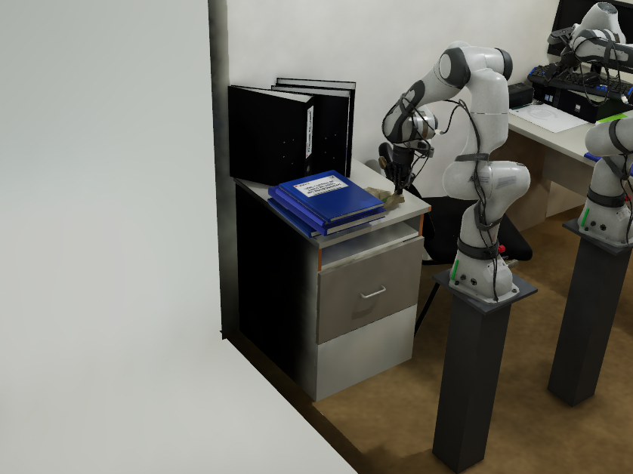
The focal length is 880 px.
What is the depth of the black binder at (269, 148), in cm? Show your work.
Real size ≈ 34.6 cm
Endpoints: (268, 184), (271, 89)
Size in the image = √((271 − 268)² + (184 − 89)²) = 95 px
Depth = focal length × real size / size in the image = 880 × 34.6 / 95 = 320.5 cm
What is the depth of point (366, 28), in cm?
332.9
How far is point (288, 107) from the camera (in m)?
3.036
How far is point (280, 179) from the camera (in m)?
3.194
